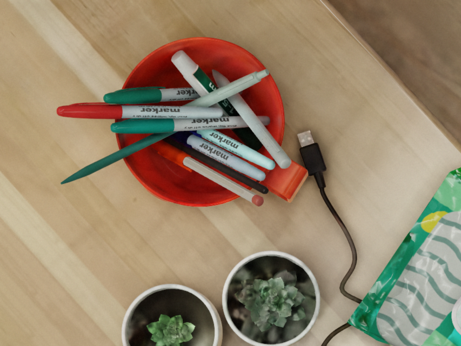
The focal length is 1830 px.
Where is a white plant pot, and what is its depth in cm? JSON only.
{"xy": [260, 283], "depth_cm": 150.3}
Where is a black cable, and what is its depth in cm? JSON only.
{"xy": [315, 157], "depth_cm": 156.3}
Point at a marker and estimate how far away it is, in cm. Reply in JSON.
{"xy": [229, 160], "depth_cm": 150.1}
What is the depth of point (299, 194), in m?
1.570
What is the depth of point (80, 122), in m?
1.582
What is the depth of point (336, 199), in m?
1.569
